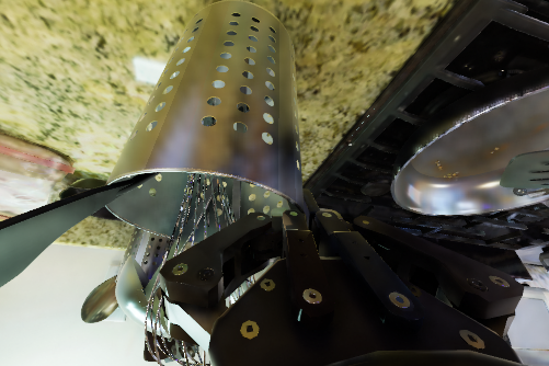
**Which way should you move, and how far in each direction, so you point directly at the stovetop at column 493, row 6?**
17.9 cm to the right / 15.2 cm up.

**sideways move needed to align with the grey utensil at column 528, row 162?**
32.8 cm to the right.

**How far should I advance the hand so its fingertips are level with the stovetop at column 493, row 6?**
8.3 cm.

